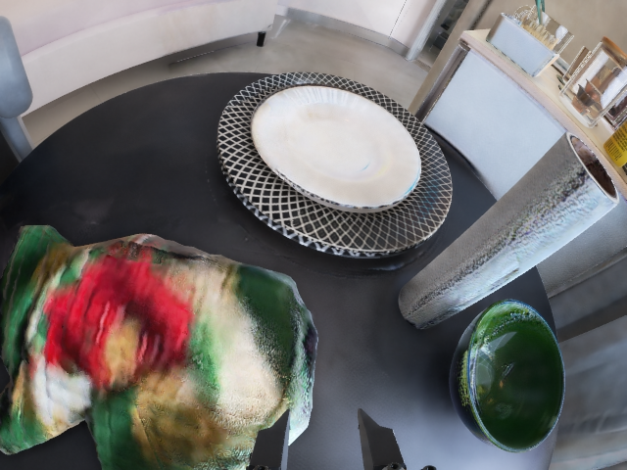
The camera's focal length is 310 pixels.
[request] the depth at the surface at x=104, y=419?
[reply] 164 mm.
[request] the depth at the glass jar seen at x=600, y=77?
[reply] 235 mm.
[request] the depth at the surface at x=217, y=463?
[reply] 173 mm.
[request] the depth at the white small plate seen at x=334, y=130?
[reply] 350 mm.
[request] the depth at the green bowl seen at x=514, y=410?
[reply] 223 mm.
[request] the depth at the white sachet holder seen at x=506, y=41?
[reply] 297 mm.
